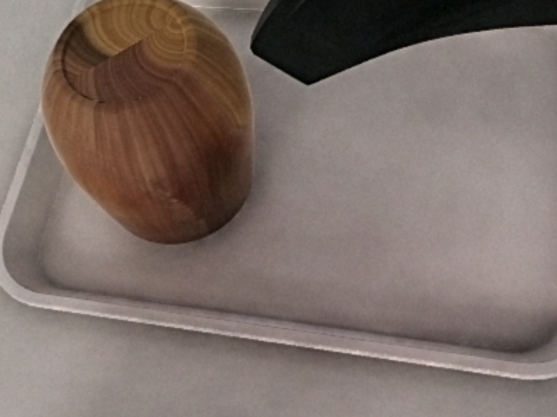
Looking at the brown wooden cup at column 113, row 120, how wide is it, in m?

0.091

